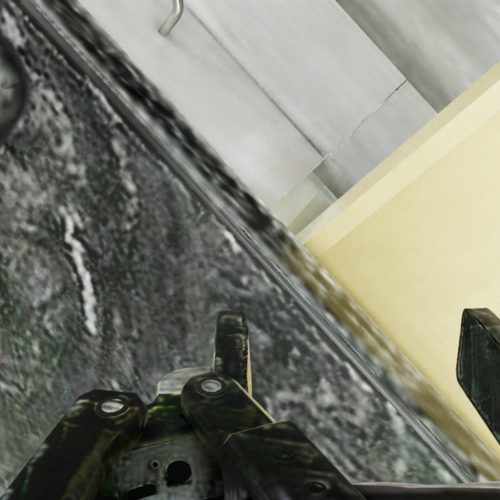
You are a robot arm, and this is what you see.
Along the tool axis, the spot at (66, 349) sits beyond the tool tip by 233 millimetres.
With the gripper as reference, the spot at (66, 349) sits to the left.
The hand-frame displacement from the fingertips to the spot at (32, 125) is 151 millimetres left, 33 millimetres up and 223 millimetres forward.
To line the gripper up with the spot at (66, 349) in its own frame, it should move 147 millimetres left and 121 millimetres down.
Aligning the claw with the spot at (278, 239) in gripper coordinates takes 5 millimetres left and 30 millimetres down.
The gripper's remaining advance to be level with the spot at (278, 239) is 193 millimetres.
